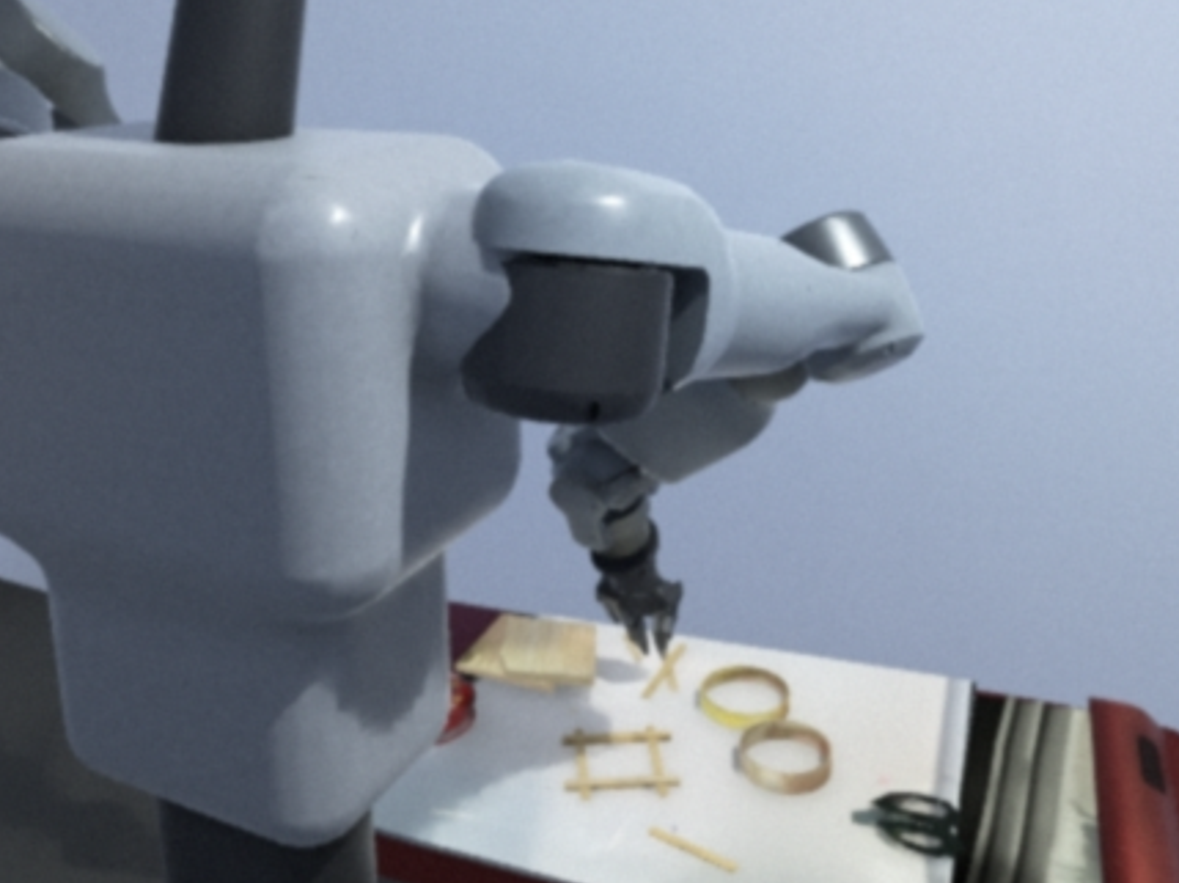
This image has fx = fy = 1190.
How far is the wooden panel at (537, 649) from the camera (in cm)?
139.5
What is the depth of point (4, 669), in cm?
266.4
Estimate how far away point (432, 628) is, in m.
0.704
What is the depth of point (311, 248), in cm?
52.5
